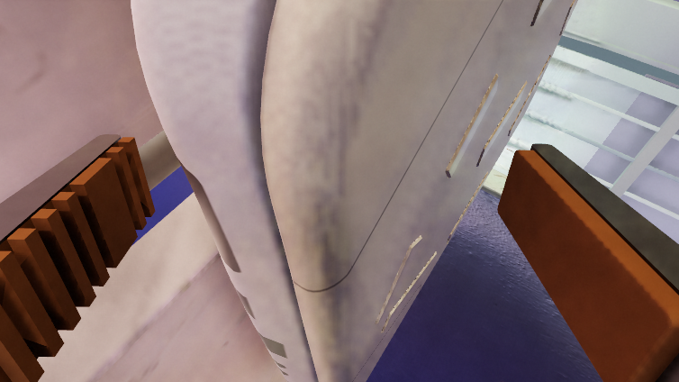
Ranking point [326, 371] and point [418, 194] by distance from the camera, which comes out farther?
point [326, 371]
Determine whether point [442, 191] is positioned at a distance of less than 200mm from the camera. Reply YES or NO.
YES
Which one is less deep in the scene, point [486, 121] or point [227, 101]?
point [227, 101]
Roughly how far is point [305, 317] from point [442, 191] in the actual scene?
58mm
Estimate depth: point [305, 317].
75mm
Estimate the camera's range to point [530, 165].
64mm
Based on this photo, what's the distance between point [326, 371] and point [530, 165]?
79mm
